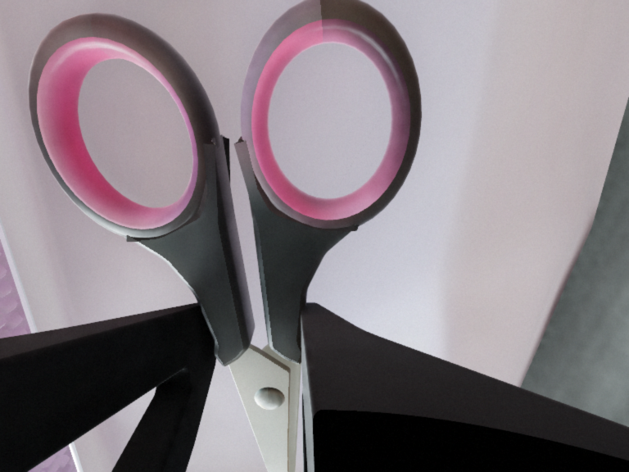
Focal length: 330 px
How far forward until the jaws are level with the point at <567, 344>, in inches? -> 1.3 inches
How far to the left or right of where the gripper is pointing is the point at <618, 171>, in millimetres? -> 104 millimetres to the right
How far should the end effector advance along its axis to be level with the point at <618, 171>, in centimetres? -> 3.8 centimetres
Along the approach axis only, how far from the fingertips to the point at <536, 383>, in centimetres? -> 3.9 centimetres
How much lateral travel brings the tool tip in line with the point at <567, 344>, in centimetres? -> 9.8 centimetres to the right
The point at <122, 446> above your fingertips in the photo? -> no
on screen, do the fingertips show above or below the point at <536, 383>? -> above
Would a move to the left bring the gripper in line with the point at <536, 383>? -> no
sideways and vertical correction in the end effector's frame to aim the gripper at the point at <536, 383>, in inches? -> 3.7 inches to the right, 1.8 inches down
